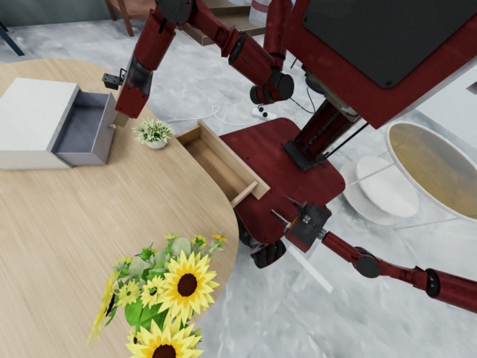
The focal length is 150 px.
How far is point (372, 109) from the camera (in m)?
0.281
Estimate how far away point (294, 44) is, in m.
0.353
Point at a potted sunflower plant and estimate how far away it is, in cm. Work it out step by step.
Location: (167, 305)
Opposite edges: (106, 282), (207, 303)
Span in pixels = √((207 − 106)² + (303 − 282)²) = 103 px
Real span ≈ 16.3 cm
Distance = focal length × real span ÷ span in pixels = 150 × 16.3 ÷ 103 = 23.7 cm
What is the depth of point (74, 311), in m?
0.300
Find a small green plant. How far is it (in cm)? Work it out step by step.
Location: (154, 140)
Opposite edges: (147, 144), (158, 119)
Span in pixels = √((158 − 147)² + (144 − 119)²) = 27 px
Real span ≈ 8.5 cm
Distance = focal length × real span ÷ span in pixels = 150 × 8.5 ÷ 27 = 47.2 cm
